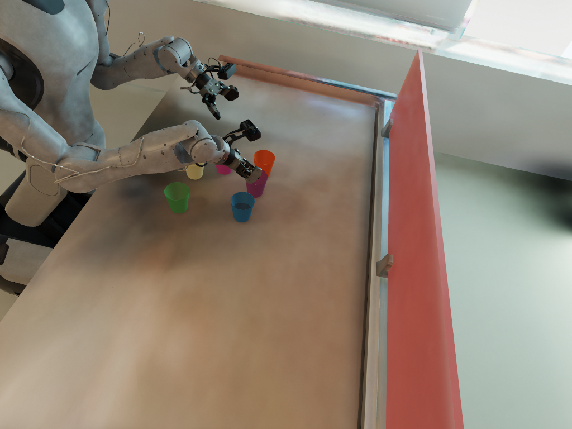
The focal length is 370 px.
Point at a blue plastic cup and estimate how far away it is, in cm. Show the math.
Position in the image: (247, 201)
Edges: (242, 191), (242, 222)
Size in pixels = 222 - 191 = 31 px
Real size ≈ 10.2 cm
Distance = focal length × real size / size in pixels = 370 × 10.2 / 31 = 121.7 cm
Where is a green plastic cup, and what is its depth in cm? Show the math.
Position in the image: (180, 205)
Edges: (176, 182), (176, 213)
Size in pixels = 213 - 182 = 31 px
Real size ≈ 10.4 cm
Distance = focal length × real size / size in pixels = 370 × 10.4 / 31 = 124.1 cm
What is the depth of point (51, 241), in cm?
174.4
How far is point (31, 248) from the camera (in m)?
1.521
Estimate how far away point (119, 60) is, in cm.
127.0
